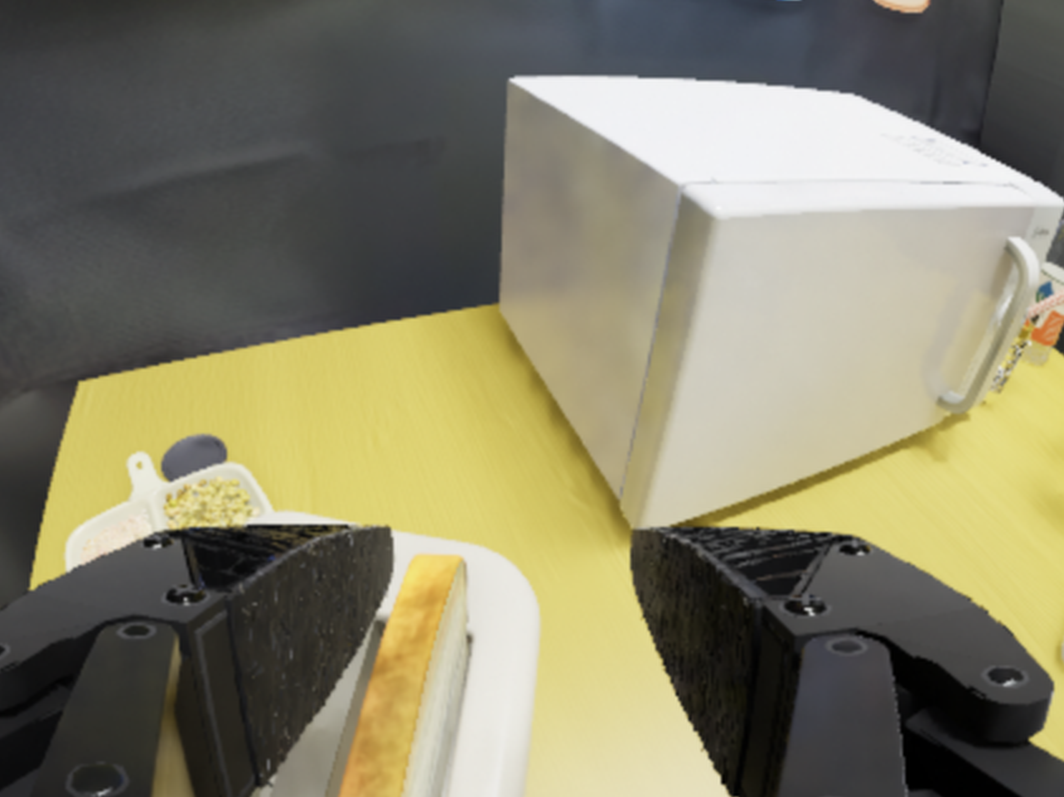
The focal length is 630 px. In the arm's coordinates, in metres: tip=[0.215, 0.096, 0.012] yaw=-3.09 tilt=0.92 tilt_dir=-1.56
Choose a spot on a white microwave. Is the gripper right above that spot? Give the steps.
White microwave: at (712, 255)
Spot straight below the gripper: (505, 695)
Gap right in the picture ≈ 0.092 m
Gap up in the picture ≈ 0.184 m
Picture right, in the arm's axes = (cos(yaw), sin(yaw)) = (cos(-3.09), sin(-3.09)) = (-0.999, -0.052)
Picture up, in the arm's axes = (-sin(yaw), cos(yaw)) = (0.052, -0.999)
Move = gap right · picture right + gap up · picture up = 0.092 · (-0.999, -0.052) + 0.184 · (0.052, -0.999) = (-0.082, -0.189) m
New position = tip + move = (0.215, 0.096) + (-0.082, -0.189) = (0.133, -0.093) m
Length of the move = √((-0.082)² + (-0.189)²) = 0.206 m
Lined up (within 0.02 m)? 0.206 ≥ 0.02, so no
